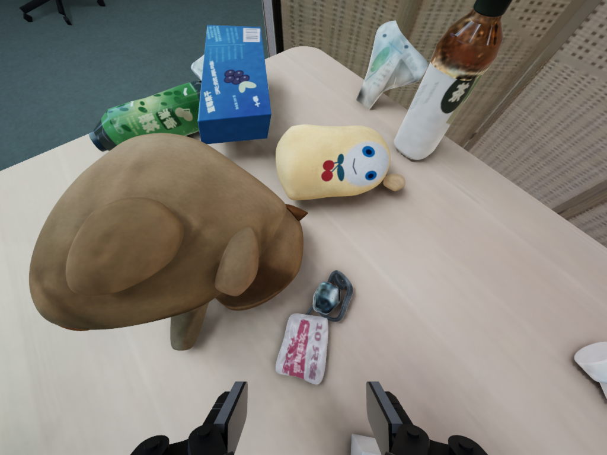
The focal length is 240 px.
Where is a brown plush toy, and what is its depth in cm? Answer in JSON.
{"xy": [93, 269], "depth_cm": 11.6}
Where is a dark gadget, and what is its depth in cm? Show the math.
Pixel: (325, 301)
Endpoints: (323, 317), (342, 273)
Span in the image = sqrt((342 - 323)^2 + (317 - 273)^2) = 48 px
Real span: about 5.6 cm
Distance from the camera = focal length * real span / span in the image = 240 * 5.6 / 48 = 28.0 cm
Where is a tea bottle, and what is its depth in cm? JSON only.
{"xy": [473, 49], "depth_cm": 24.6}
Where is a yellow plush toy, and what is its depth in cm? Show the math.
Pixel: (336, 156)
Endpoints: (276, 164), (389, 154)
Span in the image = sqrt((389 - 276)^2 + (164 - 154)^2) = 113 px
Real span: about 15.4 cm
Distance from the camera = focal length * real span / span in the image = 240 * 15.4 / 113 = 32.7 cm
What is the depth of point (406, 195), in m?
0.36
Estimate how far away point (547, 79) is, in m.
0.83
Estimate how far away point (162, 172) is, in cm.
17.4
